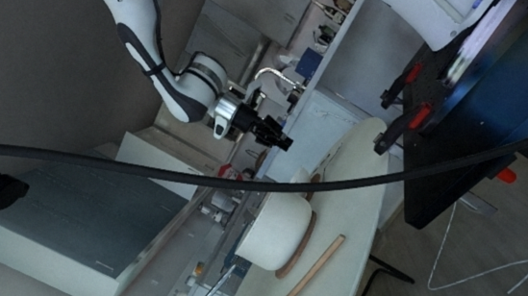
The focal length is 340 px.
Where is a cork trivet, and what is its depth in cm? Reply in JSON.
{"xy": [307, 235], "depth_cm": 75.3}
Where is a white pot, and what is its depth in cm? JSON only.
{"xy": [264, 246], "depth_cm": 73.7}
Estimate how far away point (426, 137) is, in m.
0.48
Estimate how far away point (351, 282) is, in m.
0.43
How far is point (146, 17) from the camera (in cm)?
68.5
